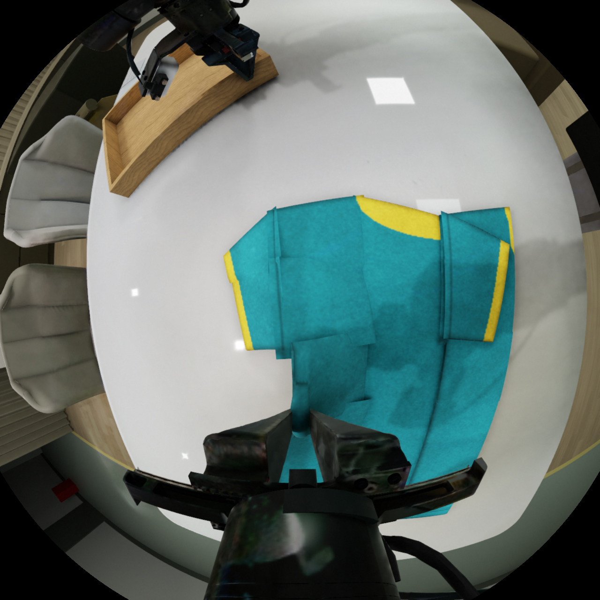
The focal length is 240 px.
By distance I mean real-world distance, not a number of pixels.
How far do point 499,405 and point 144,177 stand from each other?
56.1 centimetres

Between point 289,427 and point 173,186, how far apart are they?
307mm

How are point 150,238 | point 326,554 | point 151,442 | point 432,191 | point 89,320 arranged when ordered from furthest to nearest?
point 89,320 → point 151,442 → point 150,238 → point 432,191 → point 326,554

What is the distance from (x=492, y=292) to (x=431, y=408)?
134 mm

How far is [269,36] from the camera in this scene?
0.704 feet

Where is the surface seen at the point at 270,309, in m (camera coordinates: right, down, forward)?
(-0.025, 0.008, 0.200)

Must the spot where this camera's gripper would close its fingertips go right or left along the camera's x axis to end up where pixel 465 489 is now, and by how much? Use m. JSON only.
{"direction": "right", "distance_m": 0.074}

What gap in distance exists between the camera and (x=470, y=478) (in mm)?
69

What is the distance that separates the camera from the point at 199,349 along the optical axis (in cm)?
26.3

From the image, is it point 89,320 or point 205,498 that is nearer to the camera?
point 205,498

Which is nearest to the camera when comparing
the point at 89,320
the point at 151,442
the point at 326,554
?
the point at 326,554

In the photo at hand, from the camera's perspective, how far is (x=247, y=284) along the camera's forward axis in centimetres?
22.2

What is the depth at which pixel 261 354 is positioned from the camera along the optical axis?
246 mm

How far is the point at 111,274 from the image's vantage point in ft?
0.967

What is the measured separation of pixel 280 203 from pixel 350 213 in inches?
2.92

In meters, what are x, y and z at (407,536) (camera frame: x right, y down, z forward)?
(0.175, 0.387, 0.222)

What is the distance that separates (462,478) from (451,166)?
0.882ft

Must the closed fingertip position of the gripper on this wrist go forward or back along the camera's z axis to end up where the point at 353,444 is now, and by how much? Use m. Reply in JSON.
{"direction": "back", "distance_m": 0.078}

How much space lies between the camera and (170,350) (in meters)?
0.274

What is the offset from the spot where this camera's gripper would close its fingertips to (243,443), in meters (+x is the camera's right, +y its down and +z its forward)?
(-0.024, -0.023, -0.078)

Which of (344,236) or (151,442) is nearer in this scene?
(344,236)

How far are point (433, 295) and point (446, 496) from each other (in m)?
0.175

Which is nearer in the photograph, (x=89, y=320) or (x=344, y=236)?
(x=344, y=236)

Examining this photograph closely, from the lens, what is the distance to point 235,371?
255 mm

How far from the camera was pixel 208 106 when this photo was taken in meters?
0.217

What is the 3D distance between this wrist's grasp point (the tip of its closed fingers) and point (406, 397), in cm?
11.9

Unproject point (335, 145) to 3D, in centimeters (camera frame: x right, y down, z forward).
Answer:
(3.8, -16.4, 21.4)
